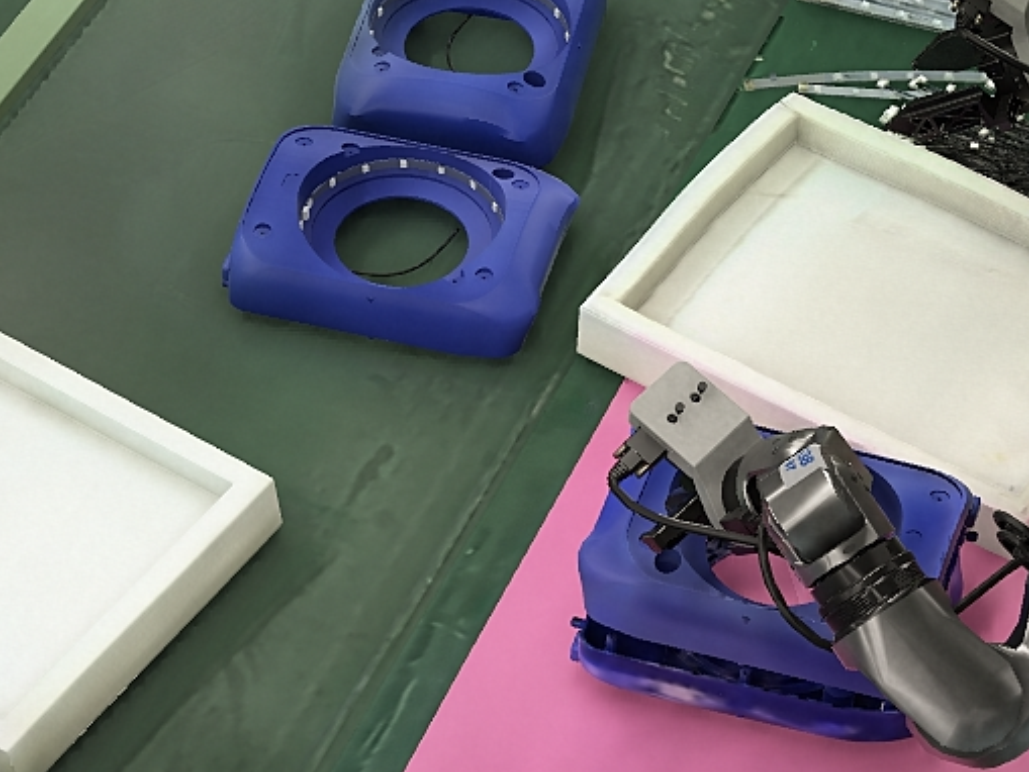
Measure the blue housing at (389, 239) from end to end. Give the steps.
Real span ≈ 22.1 cm
Endpoints: (242, 211), (549, 271)
Span in the image = √((549 − 242)² + (271 − 211)²) = 313 px
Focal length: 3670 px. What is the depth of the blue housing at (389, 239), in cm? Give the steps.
Depth = focal length × real span / span in the image = 3670 × 22.1 / 313 = 259.1 cm
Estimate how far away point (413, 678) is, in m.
2.343
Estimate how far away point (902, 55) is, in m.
2.780
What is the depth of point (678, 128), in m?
2.737
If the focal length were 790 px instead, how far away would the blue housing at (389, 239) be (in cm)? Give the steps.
Depth = focal length × real span / span in the image = 790 × 22.1 / 313 = 55.8 cm
